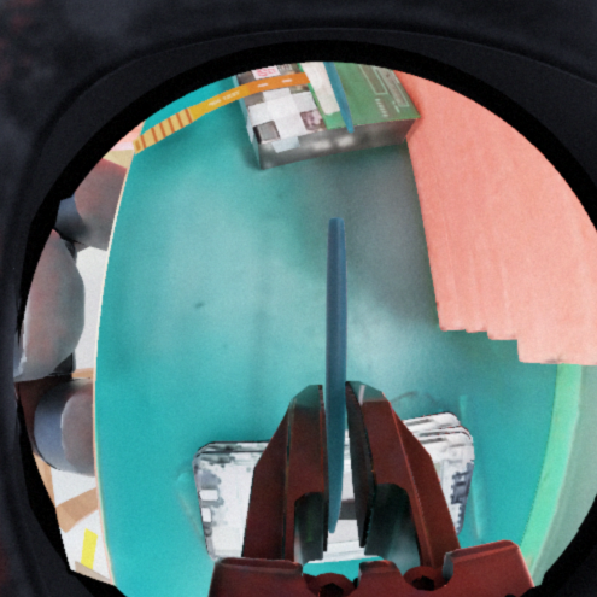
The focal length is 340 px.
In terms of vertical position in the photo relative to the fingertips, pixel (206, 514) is further down.
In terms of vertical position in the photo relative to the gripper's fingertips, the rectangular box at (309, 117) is further up.
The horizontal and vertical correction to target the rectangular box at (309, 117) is 0.01 metres left and 0.10 metres up.
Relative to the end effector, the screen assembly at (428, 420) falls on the right.
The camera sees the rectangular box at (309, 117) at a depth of 0.15 metres.
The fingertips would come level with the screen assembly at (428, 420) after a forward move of 0.05 metres.
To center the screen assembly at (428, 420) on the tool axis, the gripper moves 0.06 metres right and 0.06 metres down.
